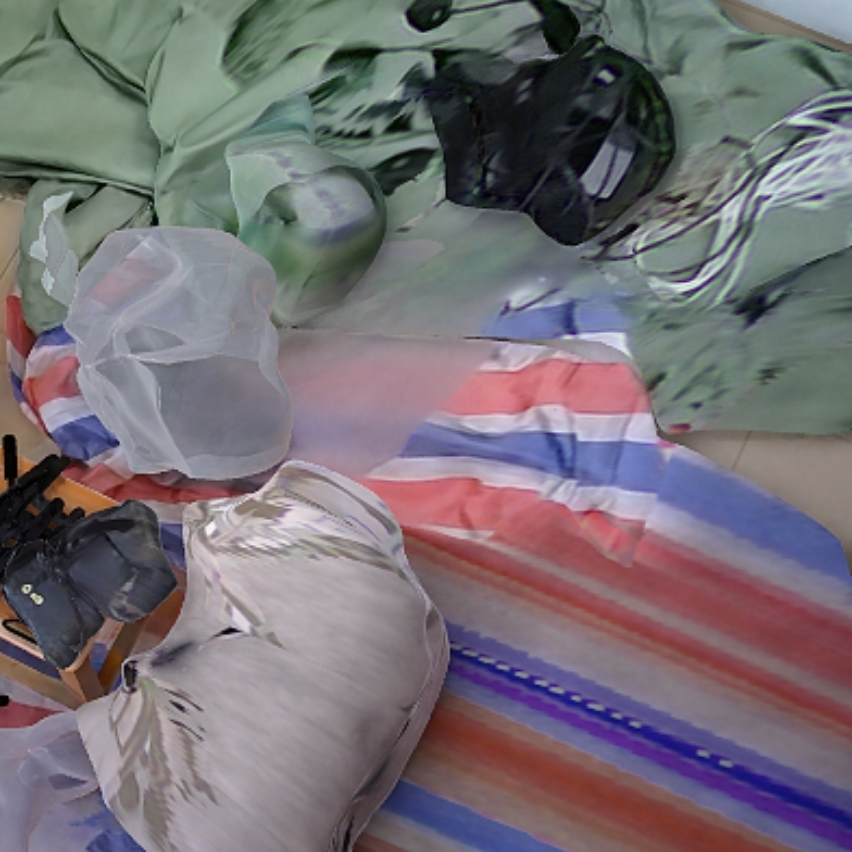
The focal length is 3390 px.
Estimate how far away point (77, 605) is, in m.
4.461
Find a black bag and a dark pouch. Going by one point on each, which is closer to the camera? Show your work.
Black bag: at (574, 144), depth ≈ 504.7 cm
Dark pouch: at (72, 579), depth ≈ 447.4 cm
Depths: 447.4 < 504.7
Closer to the camera: dark pouch
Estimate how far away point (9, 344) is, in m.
5.069
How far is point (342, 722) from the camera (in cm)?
451.0
